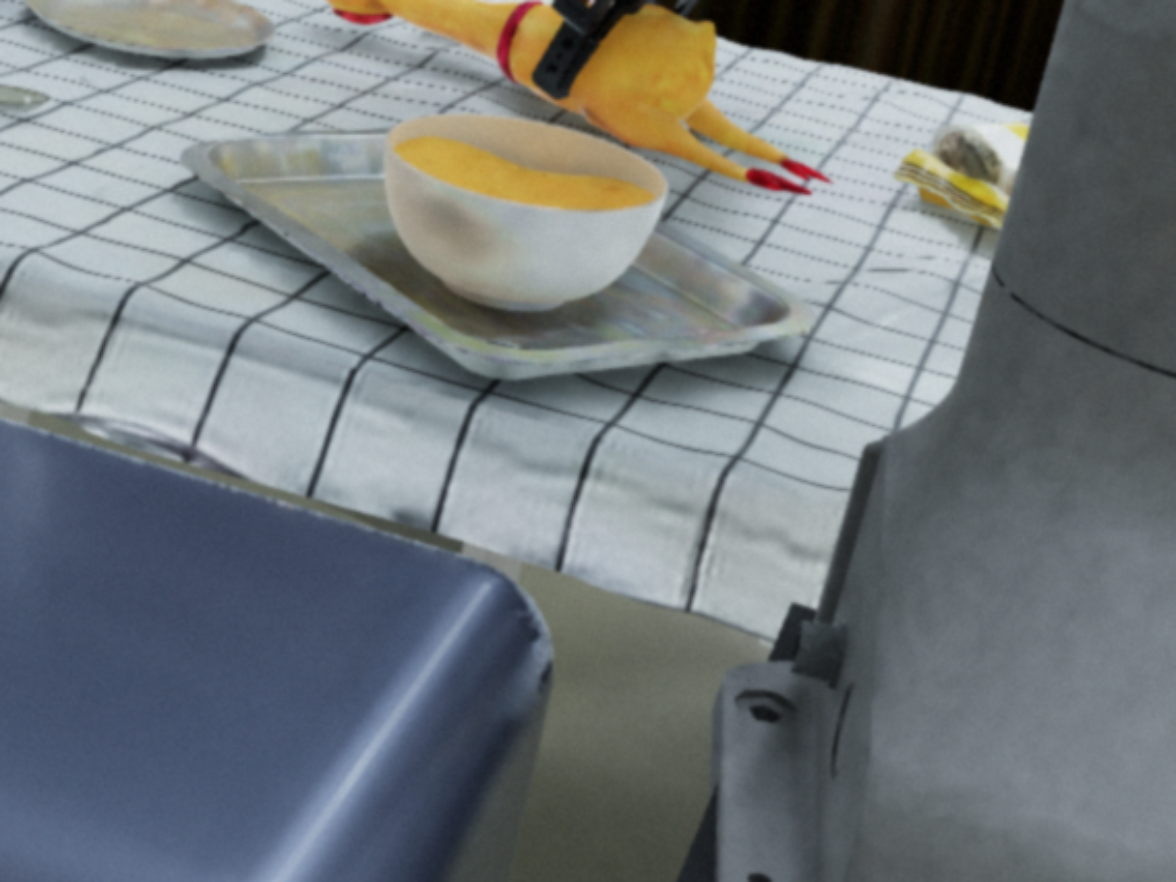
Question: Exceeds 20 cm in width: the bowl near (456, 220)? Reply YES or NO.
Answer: NO

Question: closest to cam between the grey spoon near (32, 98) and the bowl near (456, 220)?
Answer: the bowl

